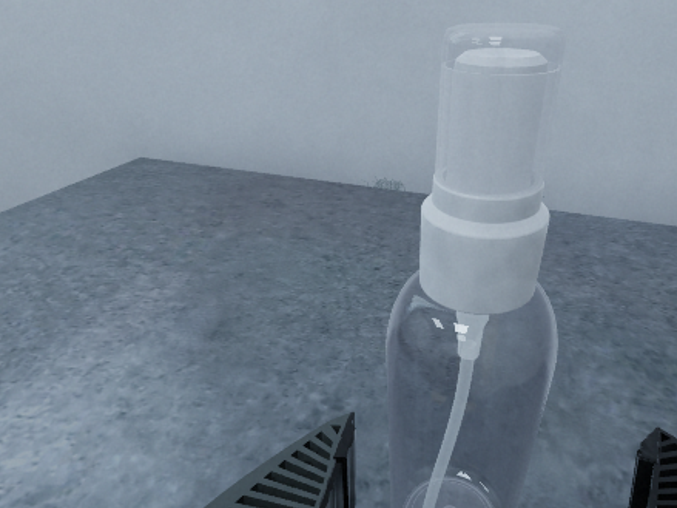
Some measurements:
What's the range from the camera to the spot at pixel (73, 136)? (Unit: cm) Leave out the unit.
52.1
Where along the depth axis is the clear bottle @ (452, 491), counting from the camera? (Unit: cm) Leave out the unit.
9.4
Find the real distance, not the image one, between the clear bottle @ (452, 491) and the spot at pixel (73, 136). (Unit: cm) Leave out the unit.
54.4
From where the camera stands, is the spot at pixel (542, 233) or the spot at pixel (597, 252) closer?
spot at pixel (542, 233)
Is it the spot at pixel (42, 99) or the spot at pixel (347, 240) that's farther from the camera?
spot at pixel (42, 99)
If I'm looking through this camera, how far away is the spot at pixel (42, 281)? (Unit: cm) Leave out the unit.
28.8
